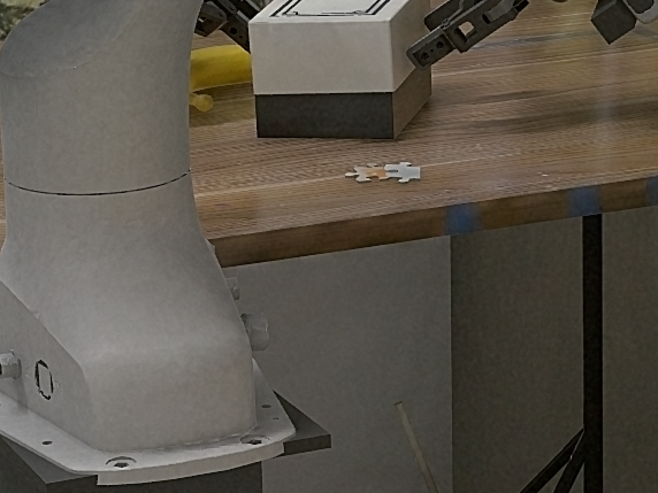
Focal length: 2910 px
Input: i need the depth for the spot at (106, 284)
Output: 1.65m
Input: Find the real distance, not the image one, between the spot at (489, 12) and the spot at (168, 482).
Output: 0.71m
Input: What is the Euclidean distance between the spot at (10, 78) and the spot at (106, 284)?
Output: 0.13m
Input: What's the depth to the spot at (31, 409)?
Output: 1.70m
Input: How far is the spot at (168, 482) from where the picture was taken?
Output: 1.71m
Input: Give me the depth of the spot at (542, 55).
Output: 2.63m
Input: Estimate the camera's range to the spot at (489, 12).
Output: 2.30m
